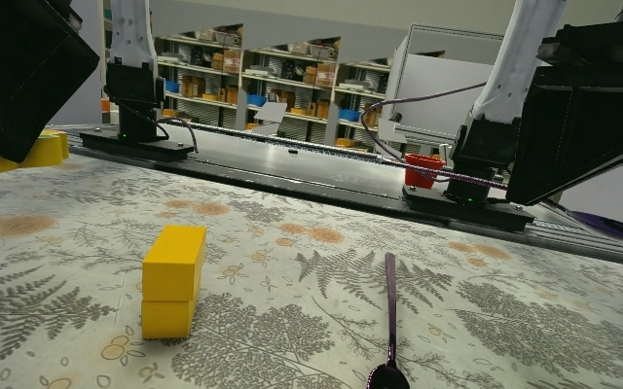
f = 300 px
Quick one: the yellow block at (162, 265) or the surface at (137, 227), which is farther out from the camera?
the surface at (137, 227)

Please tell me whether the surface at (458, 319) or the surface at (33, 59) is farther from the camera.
the surface at (458, 319)

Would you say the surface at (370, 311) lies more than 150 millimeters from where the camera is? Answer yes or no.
yes

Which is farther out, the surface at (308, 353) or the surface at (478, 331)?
the surface at (478, 331)

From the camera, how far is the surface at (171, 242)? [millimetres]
approximately 181 millimeters

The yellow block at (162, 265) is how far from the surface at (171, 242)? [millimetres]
approximately 24 millimeters

